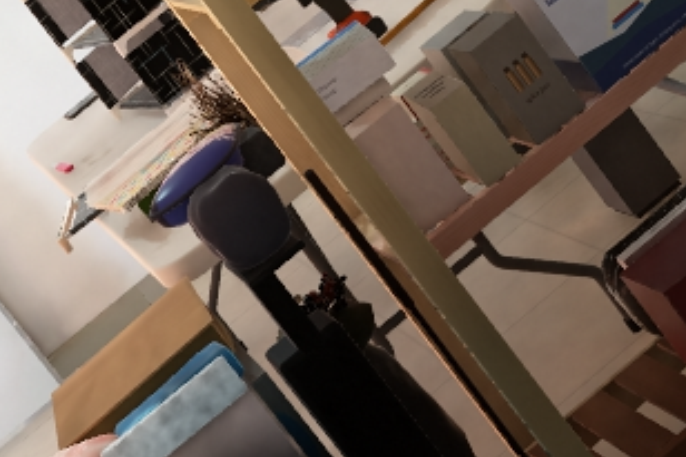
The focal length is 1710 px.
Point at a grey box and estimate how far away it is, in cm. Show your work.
Position in the image: (522, 99)
Endpoints: (477, 24), (556, 131)
Apparent span = sqrt((556 - 477)**2 + (131 - 24)**2) = 133 px
Actual span ~ 19.2 cm
Depth = focal length * actual span / apparent span = 1710 * 19.2 / 133 = 246.9 cm
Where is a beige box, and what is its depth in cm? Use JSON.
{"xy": [453, 101], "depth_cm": 245.8}
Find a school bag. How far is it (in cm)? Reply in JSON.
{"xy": [219, 163], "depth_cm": 250.7}
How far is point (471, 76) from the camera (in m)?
2.544
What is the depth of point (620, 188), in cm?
356.4
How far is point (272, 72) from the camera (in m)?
2.392
